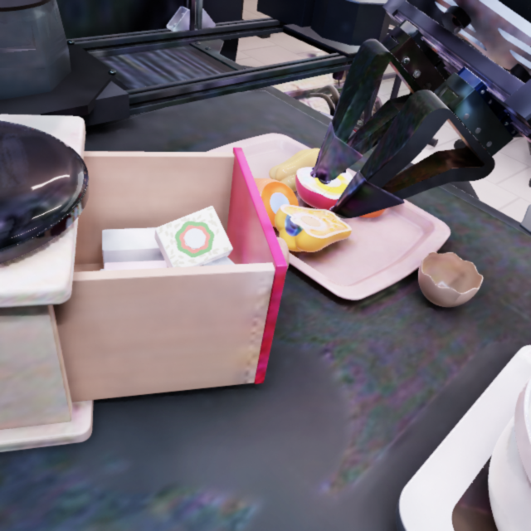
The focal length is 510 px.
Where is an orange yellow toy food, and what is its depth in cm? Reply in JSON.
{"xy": [308, 222], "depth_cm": 39.0}
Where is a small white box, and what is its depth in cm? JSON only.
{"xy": [196, 232], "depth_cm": 29.6}
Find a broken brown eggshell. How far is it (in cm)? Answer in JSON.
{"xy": [461, 275], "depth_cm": 38.2}
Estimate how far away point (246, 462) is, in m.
0.27
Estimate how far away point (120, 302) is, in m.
0.23
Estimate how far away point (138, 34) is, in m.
0.71
